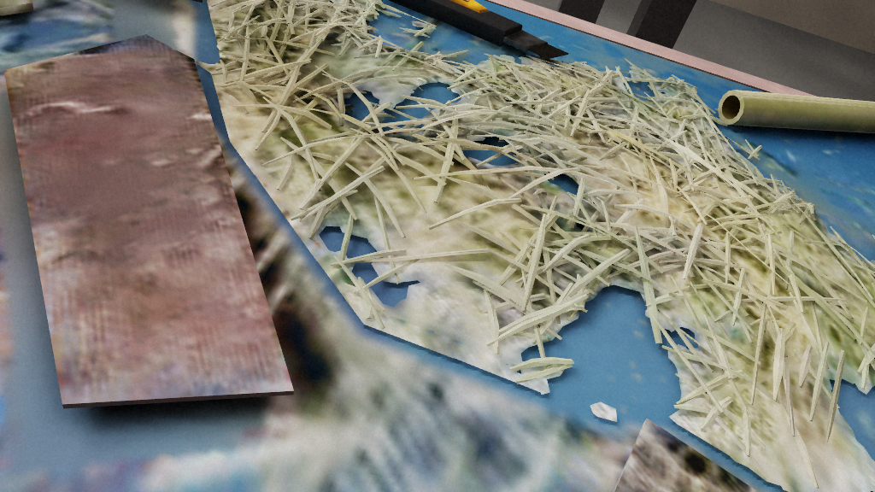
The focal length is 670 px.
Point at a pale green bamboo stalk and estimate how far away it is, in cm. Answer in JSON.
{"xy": [848, 113], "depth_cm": 44.5}
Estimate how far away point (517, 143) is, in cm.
32.4
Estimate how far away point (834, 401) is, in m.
0.257
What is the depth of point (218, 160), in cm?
26.4
